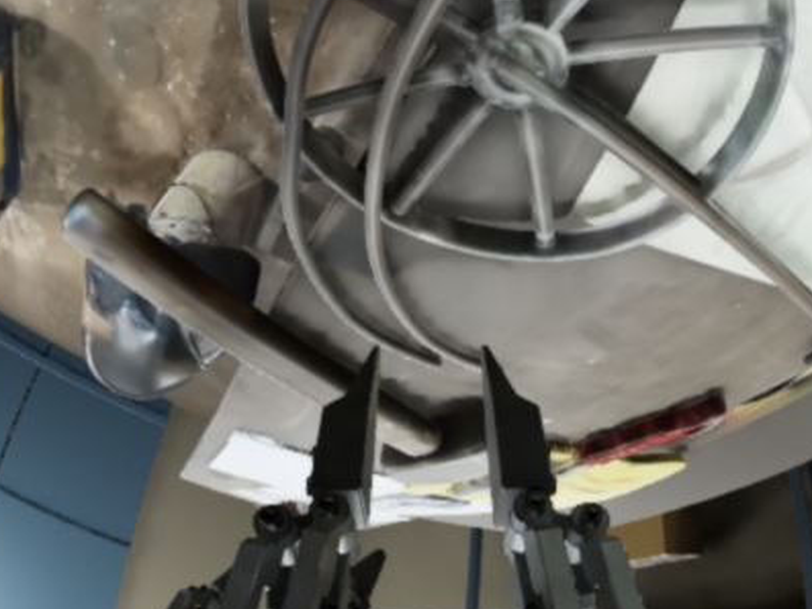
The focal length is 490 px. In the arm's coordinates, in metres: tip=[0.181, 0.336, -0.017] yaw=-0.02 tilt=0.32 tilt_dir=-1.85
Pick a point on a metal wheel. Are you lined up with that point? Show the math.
Metal wheel: pixel (508, 54)
Going straight down, the gripper lands at: (442, 229)
Offset right in the image: about 0.017 m
Offset up in the image: about 0.087 m
Image right, in the arm's axes = (cos(yaw), sin(yaw)) = (cos(-0.02), sin(-0.02)) = (1.000, -0.020)
Image up, in the arm's axes = (-sin(yaw), cos(yaw)) = (0.020, 1.000)
Move = offset right * image right + offset up * image up = 0.017 * (1.000, -0.020) + 0.087 * (0.020, 1.000) = (0.019, 0.087) m
Goal = tip + move = (0.181, 0.336) + (0.019, 0.087) = (0.200, 0.423) m
Distance to move = sqrt(0.019^2 + 0.087^2) = 0.089 m
Lined up (within 0.02 m)? 0.089 >= 0.02, so no
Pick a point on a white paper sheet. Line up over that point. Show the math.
White paper sheet: pixel (281, 462)
Going straight down, the gripper lands at: (442, 229)
Offset right in the image: about -0.163 m
Offset up in the image: about -0.354 m
Image right, in the arm's axes = (cos(yaw), sin(yaw)) = (cos(-0.02), sin(-0.02)) = (1.000, -0.020)
Image up, in the arm's axes = (-sin(yaw), cos(yaw)) = (0.020, 1.000)
Move = offset right * image right + offset up * image up = -0.163 * (1.000, -0.020) + (-0.354) * (0.020, 1.000) = (-0.170, -0.351) m
Goal = tip + move = (0.181, 0.336) + (-0.170, -0.351) = (0.011, -0.015) m
Distance to move = sqrt((-0.170)^2 + (-0.351)^2) = 0.390 m
Lined up before moving (within 0.02 m)? 0.390 >= 0.02, so no
